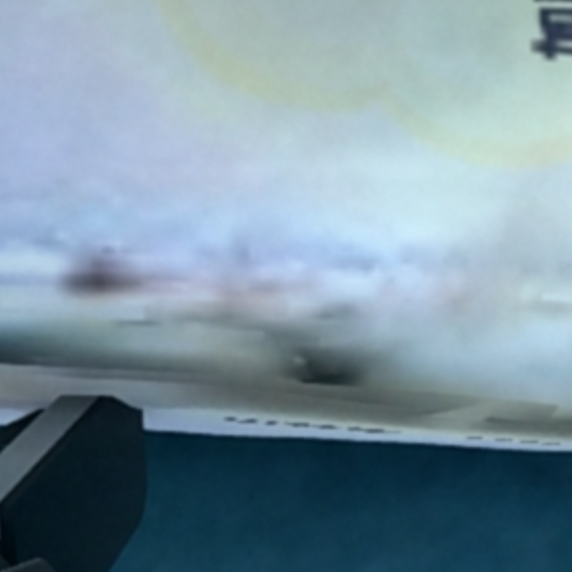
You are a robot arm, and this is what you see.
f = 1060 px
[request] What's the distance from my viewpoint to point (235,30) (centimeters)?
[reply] 10.5 centimetres.
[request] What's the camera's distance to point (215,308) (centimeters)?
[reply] 10.9 centimetres.
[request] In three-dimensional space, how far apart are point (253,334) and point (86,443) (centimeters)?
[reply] 3.2 centimetres.
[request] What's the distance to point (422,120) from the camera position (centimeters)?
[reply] 10.4 centimetres.
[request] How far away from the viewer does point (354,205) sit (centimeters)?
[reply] 10.4 centimetres.
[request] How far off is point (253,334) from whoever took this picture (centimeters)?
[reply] 11.2 centimetres.
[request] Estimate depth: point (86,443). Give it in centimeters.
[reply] 13.2 centimetres.
